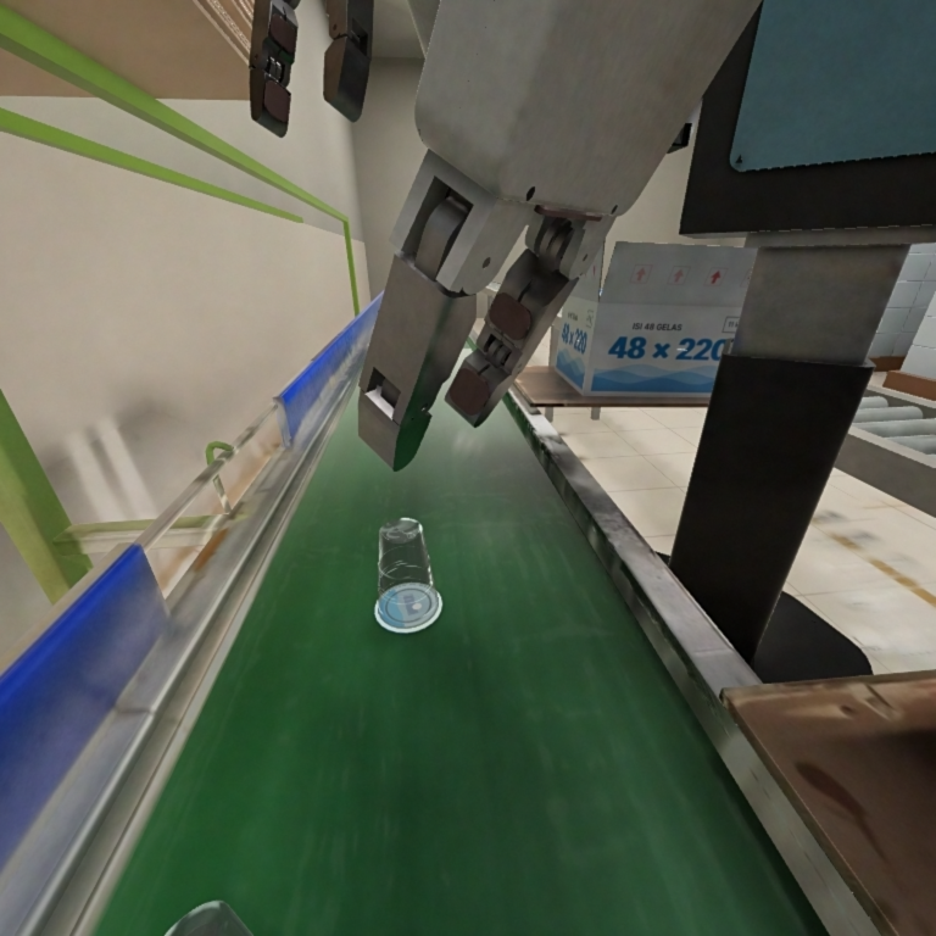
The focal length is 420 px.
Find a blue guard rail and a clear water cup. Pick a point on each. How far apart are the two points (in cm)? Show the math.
Blue guard rail: at (291, 397), depth ≈ 66.3 cm
Clear water cup: at (401, 609), depth ≈ 36.3 cm
Difference across the image ≈ 32.2 cm
Depth difference = 66.3 − 36.3 = 30.0 cm
Total distance = √(difference across the image² + depth difference²) = √(32.2² + 30.0²) = 44.0 cm
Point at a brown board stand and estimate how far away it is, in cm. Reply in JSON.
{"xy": [535, 386], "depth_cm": 87.3}
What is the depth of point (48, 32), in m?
0.507
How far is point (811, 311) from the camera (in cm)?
44.6
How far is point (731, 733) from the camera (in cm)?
26.4
